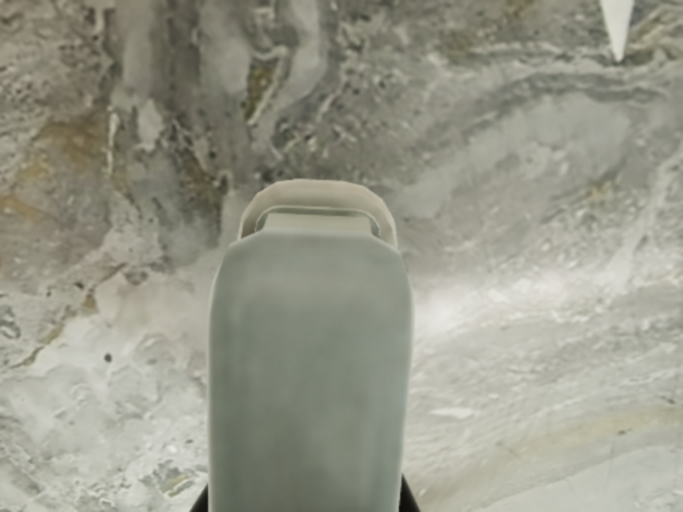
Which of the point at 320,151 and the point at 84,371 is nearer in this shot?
the point at 320,151

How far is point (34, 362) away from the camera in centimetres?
14.8

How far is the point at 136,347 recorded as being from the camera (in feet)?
0.479

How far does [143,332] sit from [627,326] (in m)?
0.133

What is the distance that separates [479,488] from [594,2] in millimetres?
137

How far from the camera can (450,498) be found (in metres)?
0.163

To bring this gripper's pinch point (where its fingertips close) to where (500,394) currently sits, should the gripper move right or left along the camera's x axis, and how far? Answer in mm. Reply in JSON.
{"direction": "right", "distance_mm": 52}

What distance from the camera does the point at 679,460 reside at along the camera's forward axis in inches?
6.22

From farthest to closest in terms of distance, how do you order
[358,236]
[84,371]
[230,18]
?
1. [84,371]
2. [230,18]
3. [358,236]

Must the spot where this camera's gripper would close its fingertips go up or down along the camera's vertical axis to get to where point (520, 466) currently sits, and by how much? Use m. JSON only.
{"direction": "down", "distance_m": 0.021}

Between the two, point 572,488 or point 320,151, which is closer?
point 320,151

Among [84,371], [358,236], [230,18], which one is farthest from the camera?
[84,371]

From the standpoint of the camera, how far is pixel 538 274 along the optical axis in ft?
0.450

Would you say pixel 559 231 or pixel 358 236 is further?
pixel 559 231

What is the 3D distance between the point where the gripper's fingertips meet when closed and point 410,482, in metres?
0.075

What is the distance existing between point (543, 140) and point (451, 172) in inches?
0.90

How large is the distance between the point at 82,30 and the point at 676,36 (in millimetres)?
134

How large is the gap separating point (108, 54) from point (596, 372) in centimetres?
15.1

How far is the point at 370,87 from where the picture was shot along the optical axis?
0.122 m

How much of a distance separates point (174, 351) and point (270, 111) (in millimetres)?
72

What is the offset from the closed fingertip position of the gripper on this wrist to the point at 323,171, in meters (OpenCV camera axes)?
(0.002, -0.064, 0.031)

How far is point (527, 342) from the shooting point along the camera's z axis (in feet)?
0.473

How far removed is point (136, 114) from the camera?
12.4 centimetres

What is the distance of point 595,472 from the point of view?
6.28 inches

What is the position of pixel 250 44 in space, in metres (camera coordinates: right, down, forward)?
(-0.021, -0.048, 0.119)

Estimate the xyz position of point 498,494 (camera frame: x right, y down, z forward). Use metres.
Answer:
(0.049, 0.074, 0.163)

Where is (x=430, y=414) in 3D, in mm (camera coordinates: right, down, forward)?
(26, 46, 153)
